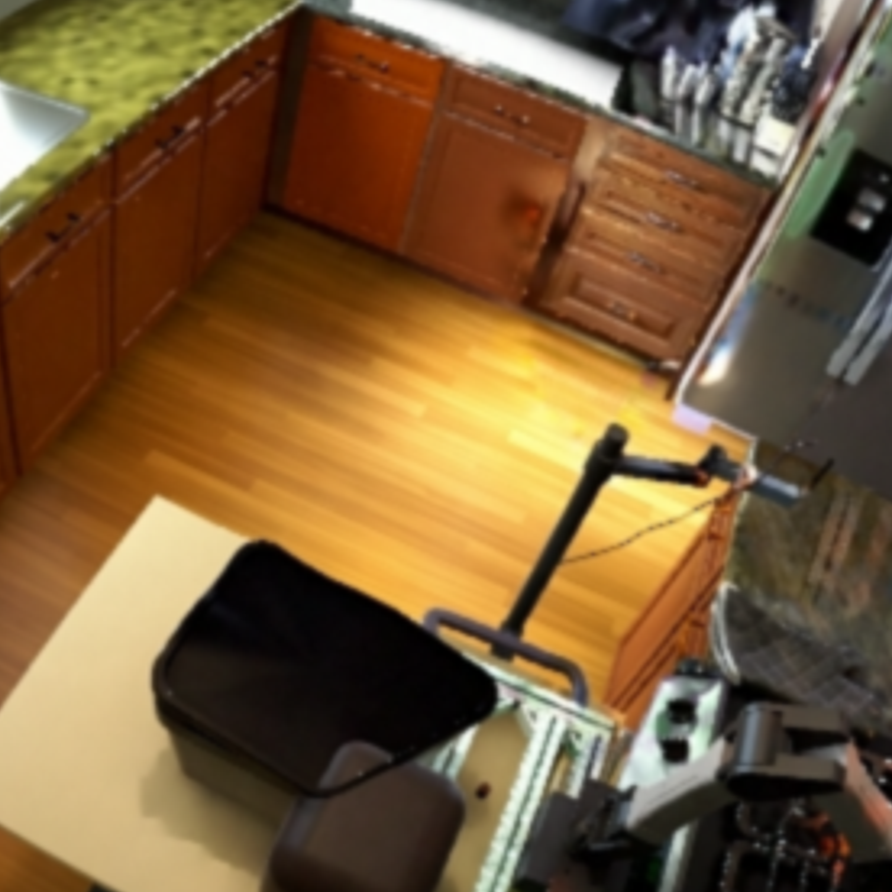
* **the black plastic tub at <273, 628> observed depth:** 1.28 metres
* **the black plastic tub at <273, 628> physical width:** 0.34 metres
